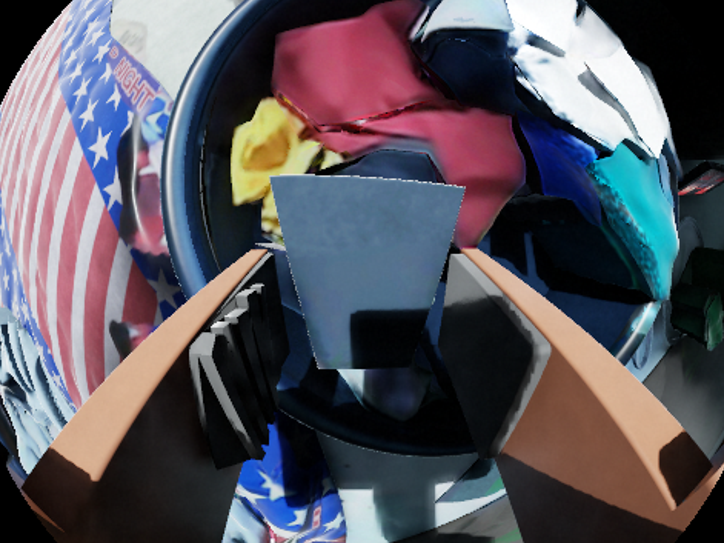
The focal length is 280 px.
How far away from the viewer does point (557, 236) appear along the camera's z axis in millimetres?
144

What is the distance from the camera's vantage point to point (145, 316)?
173 mm

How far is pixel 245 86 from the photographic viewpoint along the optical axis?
0.333ft

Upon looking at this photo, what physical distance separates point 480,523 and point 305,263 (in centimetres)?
36.7

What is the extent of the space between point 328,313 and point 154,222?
15.8 centimetres

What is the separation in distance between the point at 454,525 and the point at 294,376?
0.986 ft

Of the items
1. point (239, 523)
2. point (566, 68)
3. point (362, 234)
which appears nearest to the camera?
point (362, 234)

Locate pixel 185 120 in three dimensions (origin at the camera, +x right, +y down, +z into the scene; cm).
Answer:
(-6.5, -5.6, 7.8)

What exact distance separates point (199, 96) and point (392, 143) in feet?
0.283

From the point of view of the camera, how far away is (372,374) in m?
0.109

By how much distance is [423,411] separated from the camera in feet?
0.382

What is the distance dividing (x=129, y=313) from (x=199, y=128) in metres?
0.179

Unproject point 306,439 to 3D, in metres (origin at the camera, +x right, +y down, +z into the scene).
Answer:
(-0.043, 0.127, 0.183)

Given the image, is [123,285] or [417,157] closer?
[417,157]

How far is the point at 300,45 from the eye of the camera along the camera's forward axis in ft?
0.302

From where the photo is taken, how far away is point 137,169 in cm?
14.3

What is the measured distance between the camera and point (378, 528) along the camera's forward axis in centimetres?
21.1

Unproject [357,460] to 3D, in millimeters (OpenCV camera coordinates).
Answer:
(-4, 157, 196)

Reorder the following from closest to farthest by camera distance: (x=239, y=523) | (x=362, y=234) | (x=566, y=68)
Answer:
(x=362, y=234) < (x=566, y=68) < (x=239, y=523)

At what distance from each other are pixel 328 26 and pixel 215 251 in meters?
0.114

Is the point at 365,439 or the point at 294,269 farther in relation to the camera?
the point at 365,439

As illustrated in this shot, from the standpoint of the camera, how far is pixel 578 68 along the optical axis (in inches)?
3.17

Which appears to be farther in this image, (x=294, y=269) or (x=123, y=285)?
(x=123, y=285)
